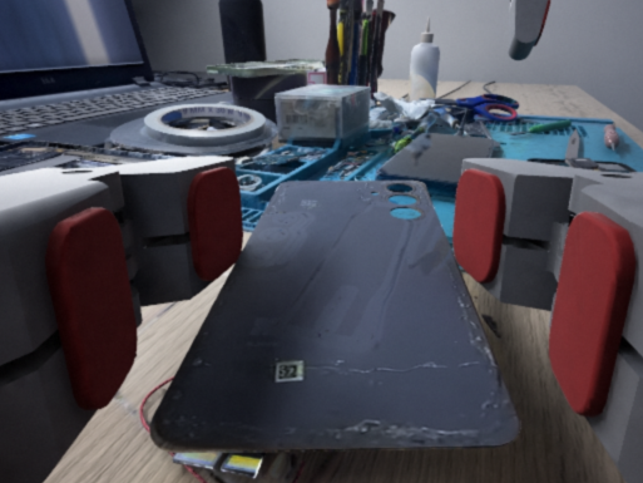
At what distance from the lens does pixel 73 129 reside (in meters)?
0.413

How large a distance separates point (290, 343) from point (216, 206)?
0.147 ft

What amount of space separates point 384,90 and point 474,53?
1.084 feet

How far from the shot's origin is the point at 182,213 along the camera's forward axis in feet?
0.352

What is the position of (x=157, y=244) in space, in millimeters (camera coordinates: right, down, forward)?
(-42, 1, 110)

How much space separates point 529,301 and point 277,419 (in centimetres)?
6.9

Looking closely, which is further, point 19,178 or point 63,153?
point 63,153

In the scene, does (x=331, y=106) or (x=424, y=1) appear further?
(x=424, y=1)

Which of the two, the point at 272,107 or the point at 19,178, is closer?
the point at 19,178

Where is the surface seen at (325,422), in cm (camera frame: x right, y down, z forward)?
(0.1, 3.6, 8.2)

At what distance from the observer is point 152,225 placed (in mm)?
106

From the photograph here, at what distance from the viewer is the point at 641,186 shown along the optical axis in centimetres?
7.1

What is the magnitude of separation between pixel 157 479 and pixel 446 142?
34.5 cm

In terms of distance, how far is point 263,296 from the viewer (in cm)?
12.3

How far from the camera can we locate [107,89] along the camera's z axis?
2.125ft

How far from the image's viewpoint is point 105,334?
69 mm

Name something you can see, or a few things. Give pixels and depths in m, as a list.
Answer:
- white squeeze bottle (426,69): 0.604 m
- grey phone back cover (280,373): 0.095 m
- tape roll (204,138): 0.342 m
- dark reddish-brown screwdriver (335,58): 0.432 m
- clear parts box (329,123): 0.360 m
- black round speaker (252,40): 0.764 m

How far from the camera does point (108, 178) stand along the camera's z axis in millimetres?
90
